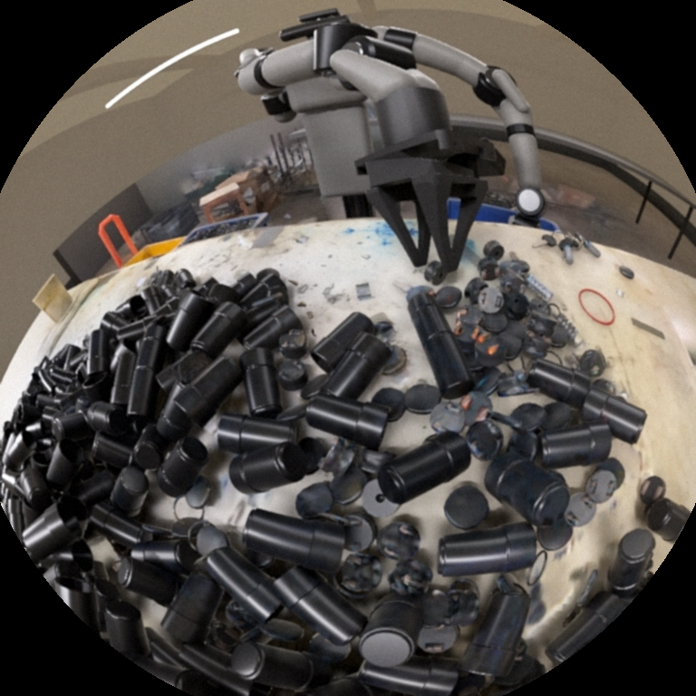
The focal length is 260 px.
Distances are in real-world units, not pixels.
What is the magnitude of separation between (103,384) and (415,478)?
0.743ft

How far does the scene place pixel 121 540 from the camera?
3.58 inches

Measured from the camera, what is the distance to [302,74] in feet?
0.60

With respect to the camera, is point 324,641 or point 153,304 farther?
point 153,304

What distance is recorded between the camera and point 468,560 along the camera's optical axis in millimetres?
76

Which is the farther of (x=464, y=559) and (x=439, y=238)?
(x=439, y=238)

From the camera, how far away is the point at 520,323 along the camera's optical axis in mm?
162

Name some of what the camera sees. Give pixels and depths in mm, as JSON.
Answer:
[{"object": "long black cylinder", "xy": [421, 313], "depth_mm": 171}]

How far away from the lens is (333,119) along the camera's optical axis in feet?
1.62

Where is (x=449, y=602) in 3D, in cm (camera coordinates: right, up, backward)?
(4.9, -12.2, -7.6)

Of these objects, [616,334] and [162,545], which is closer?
[162,545]

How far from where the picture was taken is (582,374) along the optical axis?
117 millimetres

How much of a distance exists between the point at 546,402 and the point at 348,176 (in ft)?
2.40

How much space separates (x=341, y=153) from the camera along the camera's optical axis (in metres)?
0.58

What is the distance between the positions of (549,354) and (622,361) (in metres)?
0.09

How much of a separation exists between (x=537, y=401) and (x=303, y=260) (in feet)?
0.83

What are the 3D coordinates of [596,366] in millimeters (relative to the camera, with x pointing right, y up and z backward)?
(173, -13, -124)

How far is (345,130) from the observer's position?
1.697ft
